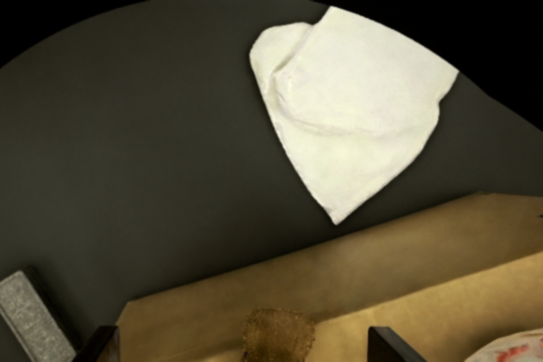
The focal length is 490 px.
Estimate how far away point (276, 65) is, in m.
0.58
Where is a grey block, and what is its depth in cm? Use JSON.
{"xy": [24, 289], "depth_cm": 57.4}
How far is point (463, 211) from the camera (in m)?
0.54
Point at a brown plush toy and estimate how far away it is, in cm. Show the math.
Pixel: (286, 329)
Edges: (242, 334), (315, 334)
Apparent span = 315 - 242 = 73 px
Physical span ≈ 4.9 cm
Depth = focal length · physical span / apparent span = 490 · 4.9 / 73 = 32.9 cm
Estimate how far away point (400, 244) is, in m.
0.49
